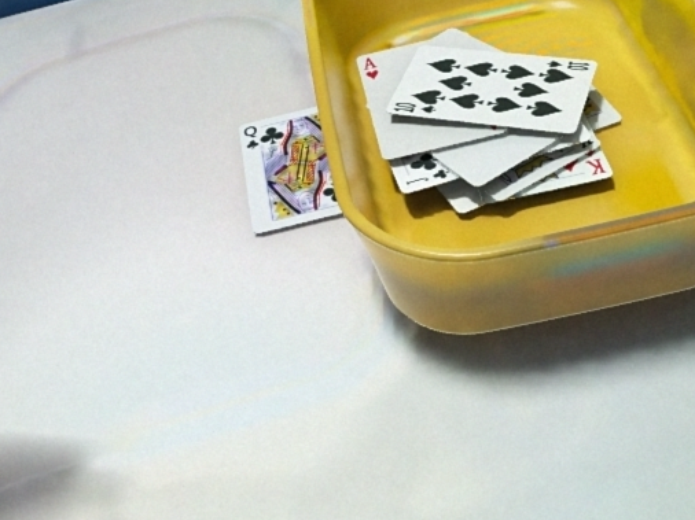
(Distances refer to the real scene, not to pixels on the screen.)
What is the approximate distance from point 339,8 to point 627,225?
0.24 metres

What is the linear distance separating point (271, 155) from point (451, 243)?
116 millimetres

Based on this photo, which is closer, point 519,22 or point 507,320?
point 507,320

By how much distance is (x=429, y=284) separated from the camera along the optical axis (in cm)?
39.1

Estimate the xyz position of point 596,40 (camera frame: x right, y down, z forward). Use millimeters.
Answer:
(126, -111, 548)

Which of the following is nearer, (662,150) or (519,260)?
(519,260)

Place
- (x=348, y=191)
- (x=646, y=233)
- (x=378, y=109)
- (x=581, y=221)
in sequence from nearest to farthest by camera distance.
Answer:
(x=646, y=233), (x=348, y=191), (x=581, y=221), (x=378, y=109)

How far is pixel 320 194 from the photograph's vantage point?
50.4 centimetres

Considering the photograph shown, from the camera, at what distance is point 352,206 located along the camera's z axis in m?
0.40

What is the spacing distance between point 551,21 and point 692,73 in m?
0.12

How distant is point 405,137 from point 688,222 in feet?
0.50

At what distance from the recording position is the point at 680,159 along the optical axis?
471 millimetres

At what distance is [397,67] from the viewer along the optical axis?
52.7 cm

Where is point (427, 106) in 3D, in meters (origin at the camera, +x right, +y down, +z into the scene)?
(0.036, -0.070, 0.492)

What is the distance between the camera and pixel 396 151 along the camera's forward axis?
48.1 cm

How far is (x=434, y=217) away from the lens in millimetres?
475

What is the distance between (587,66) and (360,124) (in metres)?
0.11

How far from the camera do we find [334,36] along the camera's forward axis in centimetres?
55.0

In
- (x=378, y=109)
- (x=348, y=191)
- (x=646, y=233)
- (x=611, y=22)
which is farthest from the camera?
(x=611, y=22)

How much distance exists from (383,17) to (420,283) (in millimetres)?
229

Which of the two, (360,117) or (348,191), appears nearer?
(348,191)

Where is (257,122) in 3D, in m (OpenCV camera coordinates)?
(-0.046, -0.070, 0.554)

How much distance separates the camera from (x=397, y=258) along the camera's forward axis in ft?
1.27
